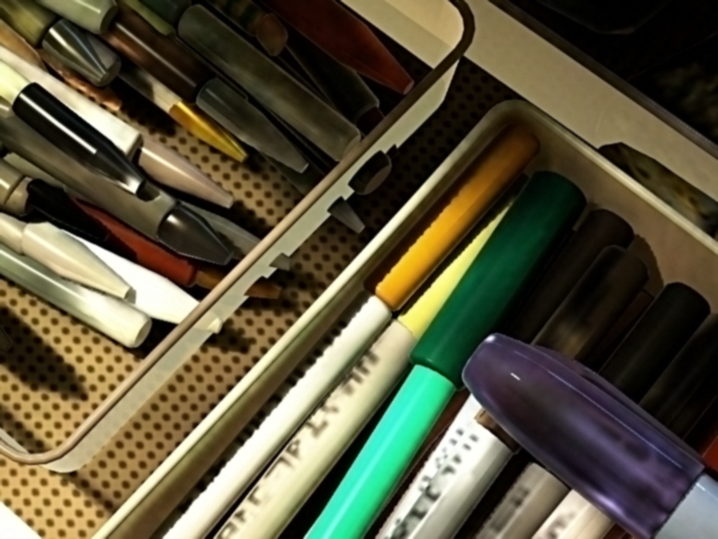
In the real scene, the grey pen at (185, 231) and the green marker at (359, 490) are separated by 7.1 cm, point to point.
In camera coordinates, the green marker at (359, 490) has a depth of 39.5 cm.
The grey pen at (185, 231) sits 41.6 cm from the camera.
